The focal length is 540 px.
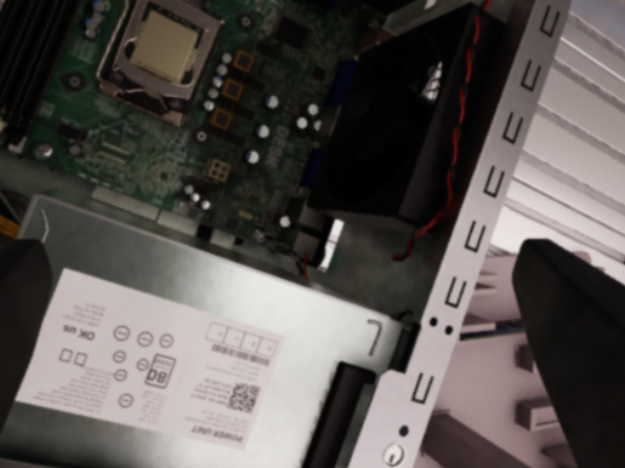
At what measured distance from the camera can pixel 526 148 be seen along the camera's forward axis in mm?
436

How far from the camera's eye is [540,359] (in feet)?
0.308

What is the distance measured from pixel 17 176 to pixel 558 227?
416 mm

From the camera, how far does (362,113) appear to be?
0.971 ft

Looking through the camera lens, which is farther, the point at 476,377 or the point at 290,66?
the point at 476,377

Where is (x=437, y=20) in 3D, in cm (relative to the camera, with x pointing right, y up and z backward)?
(5.4, 9.4, -23.5)

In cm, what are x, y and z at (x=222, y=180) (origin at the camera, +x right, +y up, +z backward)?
(-5.3, 3.2, -31.2)

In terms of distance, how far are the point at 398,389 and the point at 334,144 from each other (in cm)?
14.3

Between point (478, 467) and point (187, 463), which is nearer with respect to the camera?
point (187, 463)

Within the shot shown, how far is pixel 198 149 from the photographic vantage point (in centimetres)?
31.5

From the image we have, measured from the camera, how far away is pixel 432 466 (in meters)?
0.420

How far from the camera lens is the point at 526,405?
44.1 centimetres

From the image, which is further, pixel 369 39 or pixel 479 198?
pixel 369 39

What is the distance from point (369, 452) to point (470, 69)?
0.148 metres

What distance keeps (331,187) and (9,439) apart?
0.586 ft

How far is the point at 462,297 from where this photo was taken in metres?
0.205

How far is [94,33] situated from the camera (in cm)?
28.0
